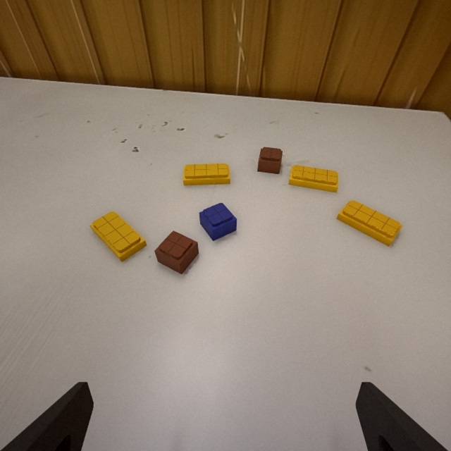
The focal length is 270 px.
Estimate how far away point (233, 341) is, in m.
0.235
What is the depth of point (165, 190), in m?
0.367
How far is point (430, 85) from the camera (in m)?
0.508
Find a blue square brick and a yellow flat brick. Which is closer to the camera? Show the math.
Blue square brick: pixel (216, 215), depth ≈ 30.3 cm
Yellow flat brick: pixel (218, 170), depth ≈ 37.3 cm
Compare the depths: 30.3 < 37.3
Closer to the camera: blue square brick
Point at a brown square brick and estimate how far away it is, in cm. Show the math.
Position in the image: (174, 244)
Endpoints: (161, 243), (193, 260)
Apparent size = √((193 − 161)² + (260 − 243)²) = 36 px
Actual size ≈ 3.8 cm
Depth = focal length × actual size / apparent size = 270 × 3.8 / 36 = 28.5 cm
